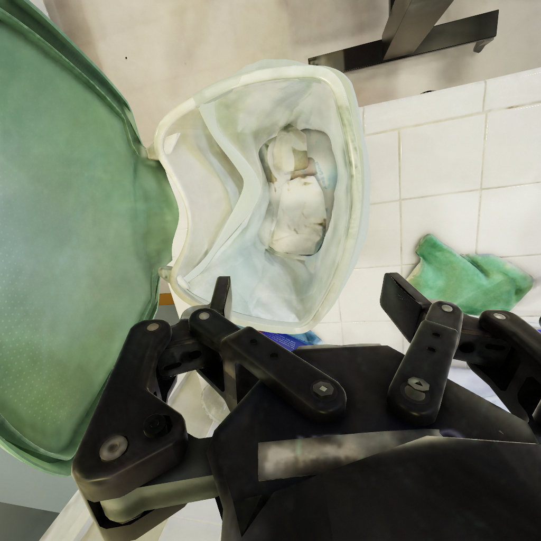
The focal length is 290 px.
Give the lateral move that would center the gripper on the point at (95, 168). 16cm left.
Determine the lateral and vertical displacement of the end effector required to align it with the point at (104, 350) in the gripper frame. 16cm left, 9cm down.
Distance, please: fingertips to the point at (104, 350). 20cm.
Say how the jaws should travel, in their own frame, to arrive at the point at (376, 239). 18cm right, 8cm down, 30cm forward.
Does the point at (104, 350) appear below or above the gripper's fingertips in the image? Below.
